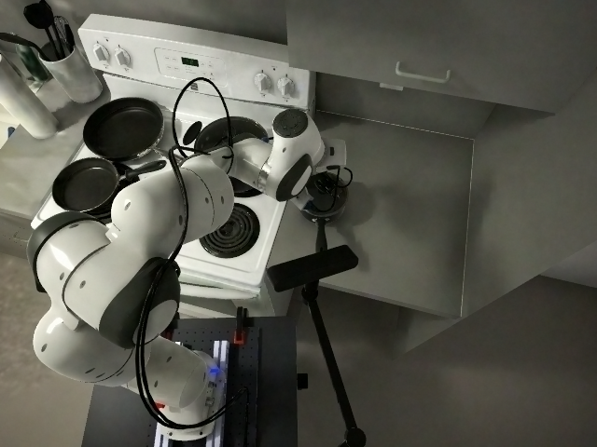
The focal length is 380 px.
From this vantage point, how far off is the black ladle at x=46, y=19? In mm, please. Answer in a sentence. The z-distance from the camera to the black ladle at x=46, y=19 is 1173 millimeters.
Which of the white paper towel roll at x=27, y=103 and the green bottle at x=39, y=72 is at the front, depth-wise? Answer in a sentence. Weighing the white paper towel roll at x=27, y=103 against the green bottle at x=39, y=72 for camera distance, the nearer is the white paper towel roll.
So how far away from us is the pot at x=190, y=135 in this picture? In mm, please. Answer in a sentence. By my estimate, the pot at x=190, y=135 is 1173 millimeters from the camera.
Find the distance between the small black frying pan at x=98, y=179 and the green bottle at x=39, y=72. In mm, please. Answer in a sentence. The Euclidean distance from the small black frying pan at x=98, y=179 to the green bottle at x=39, y=72 measures 557 millimeters.
